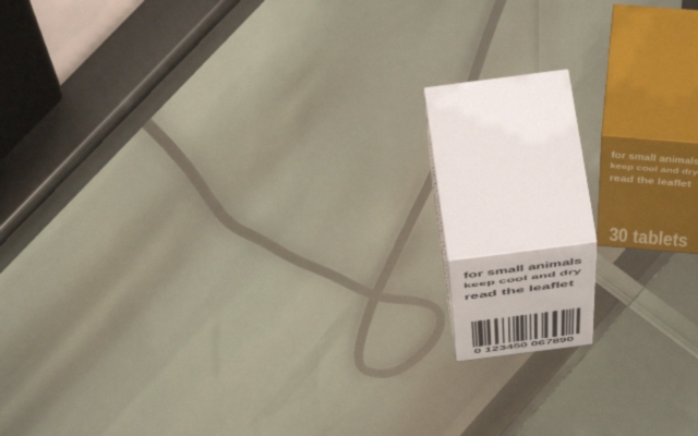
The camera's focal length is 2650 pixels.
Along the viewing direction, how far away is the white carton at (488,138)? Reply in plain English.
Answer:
Roughly 107.7cm.
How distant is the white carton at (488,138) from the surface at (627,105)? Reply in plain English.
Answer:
That's roughly 5.9cm.
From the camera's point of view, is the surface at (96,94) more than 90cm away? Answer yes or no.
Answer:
yes
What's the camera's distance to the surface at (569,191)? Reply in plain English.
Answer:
Maybe 106.5cm.
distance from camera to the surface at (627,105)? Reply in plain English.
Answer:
Depth: 107.9cm.
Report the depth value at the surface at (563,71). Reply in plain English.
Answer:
Roughly 108.7cm from the viewpoint.
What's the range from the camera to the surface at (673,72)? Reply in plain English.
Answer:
Its depth is about 108.4cm.
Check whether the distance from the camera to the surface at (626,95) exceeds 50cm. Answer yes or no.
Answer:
yes
